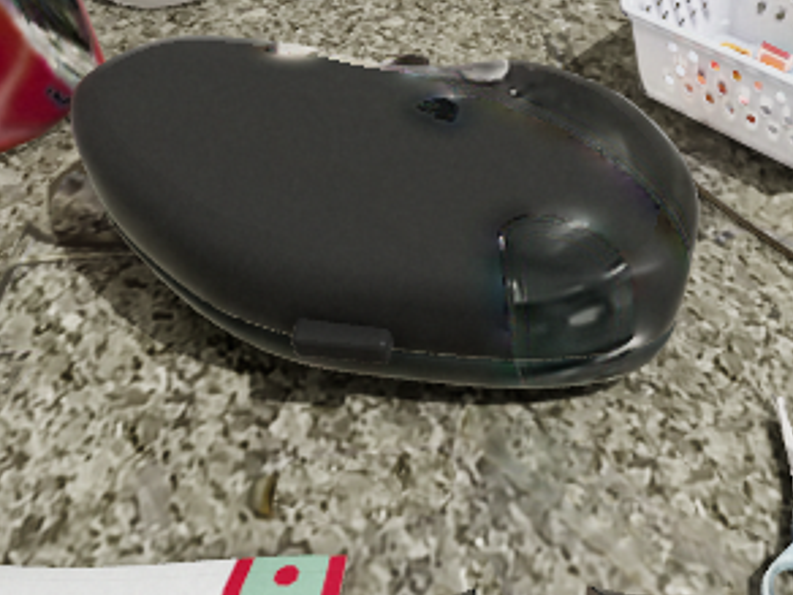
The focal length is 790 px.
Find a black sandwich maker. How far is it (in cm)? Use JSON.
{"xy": [408, 275], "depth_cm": 26.6}
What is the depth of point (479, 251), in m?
0.269
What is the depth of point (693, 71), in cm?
40.5
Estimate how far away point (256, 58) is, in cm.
34.3
